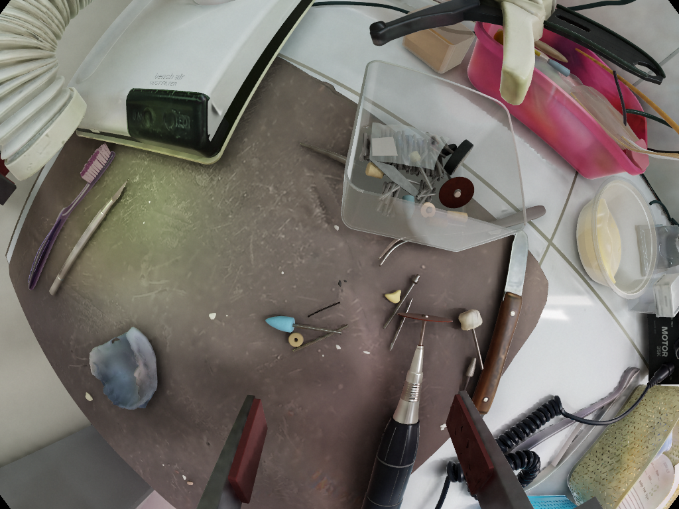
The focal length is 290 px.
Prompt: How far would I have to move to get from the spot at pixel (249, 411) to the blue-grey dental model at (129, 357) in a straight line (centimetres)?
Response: 15.0 cm

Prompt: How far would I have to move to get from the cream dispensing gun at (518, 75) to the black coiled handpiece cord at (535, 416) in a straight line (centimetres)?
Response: 23.7 cm

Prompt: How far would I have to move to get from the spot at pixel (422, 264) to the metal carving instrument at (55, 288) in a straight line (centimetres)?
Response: 34.3 cm

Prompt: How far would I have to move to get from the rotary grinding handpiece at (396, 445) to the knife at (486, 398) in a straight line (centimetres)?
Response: 7.1 cm

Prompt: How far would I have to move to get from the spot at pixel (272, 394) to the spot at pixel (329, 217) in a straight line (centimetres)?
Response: 13.1 cm

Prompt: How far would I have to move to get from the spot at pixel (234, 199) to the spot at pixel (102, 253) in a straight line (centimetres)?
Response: 14.1 cm

